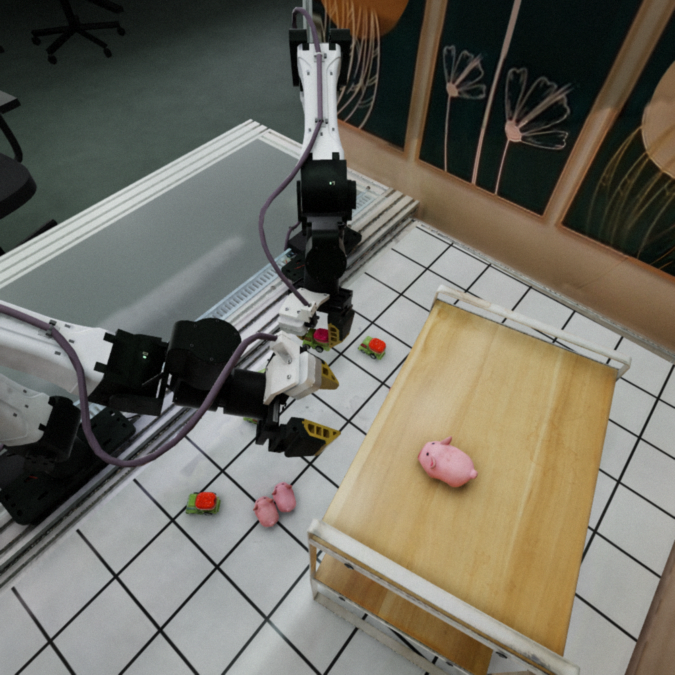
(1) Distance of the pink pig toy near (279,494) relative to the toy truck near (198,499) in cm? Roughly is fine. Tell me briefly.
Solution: Estimated: 12 cm.
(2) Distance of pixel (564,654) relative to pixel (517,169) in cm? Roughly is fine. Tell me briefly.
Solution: Estimated: 83 cm.
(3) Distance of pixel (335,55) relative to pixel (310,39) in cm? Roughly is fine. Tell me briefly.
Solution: Estimated: 49 cm.
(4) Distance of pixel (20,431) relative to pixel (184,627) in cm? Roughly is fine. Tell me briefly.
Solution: Estimated: 33 cm.
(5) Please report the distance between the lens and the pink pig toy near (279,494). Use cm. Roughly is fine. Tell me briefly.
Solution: 70 cm from the camera.
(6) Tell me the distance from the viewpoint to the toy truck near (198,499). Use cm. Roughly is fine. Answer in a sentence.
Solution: It's 69 cm away.
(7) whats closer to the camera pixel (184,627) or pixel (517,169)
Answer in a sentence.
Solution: It looks like pixel (184,627) is nearer.
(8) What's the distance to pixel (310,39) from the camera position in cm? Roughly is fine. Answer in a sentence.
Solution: It's about 107 cm away.
